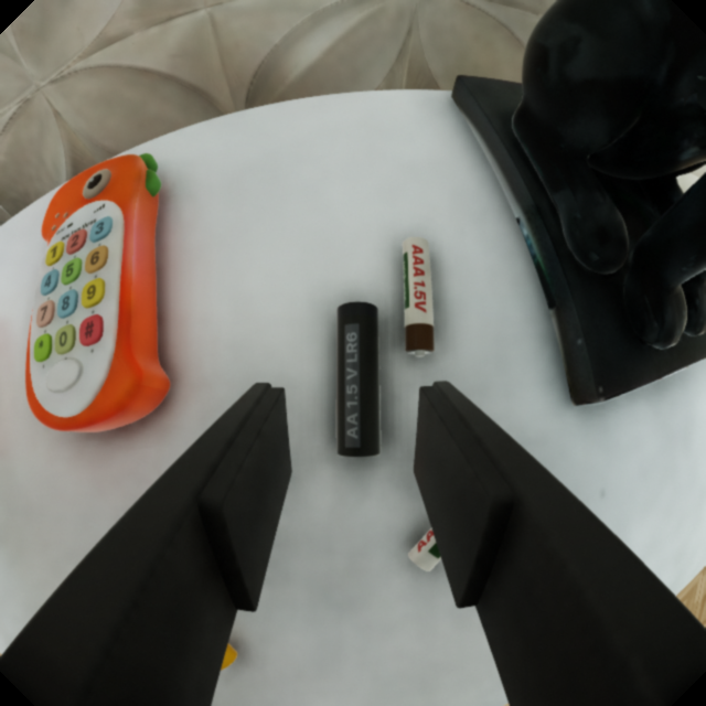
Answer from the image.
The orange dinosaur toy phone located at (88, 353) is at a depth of 0.088 metres.
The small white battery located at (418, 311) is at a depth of 0.108 metres.
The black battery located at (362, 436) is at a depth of 0.095 metres.
